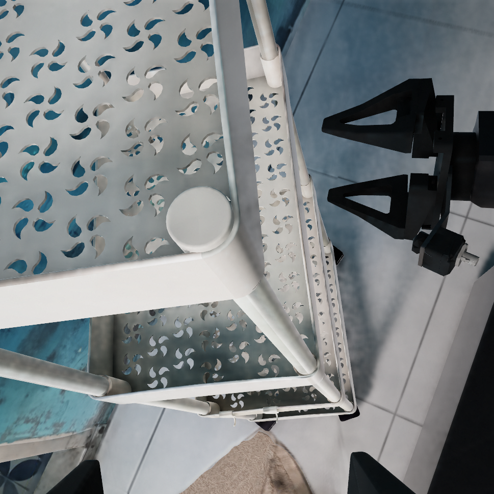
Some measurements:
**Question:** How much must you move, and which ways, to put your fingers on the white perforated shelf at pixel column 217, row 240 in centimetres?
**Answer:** 0.2 centimeters left, then 3.5 centimeters up, then 4.9 centimeters forward

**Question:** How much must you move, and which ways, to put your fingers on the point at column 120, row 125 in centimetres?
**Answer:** 4.4 centimeters left, then 5.5 centimeters up, then 14.4 centimeters forward

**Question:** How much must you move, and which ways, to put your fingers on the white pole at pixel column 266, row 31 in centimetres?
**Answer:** 4.0 centimeters right, then 10.6 centimeters up, then 41.2 centimeters forward

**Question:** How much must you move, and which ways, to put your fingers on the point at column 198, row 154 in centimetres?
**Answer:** 1.0 centimeters left, then 4.6 centimeters up, then 12.3 centimeters forward

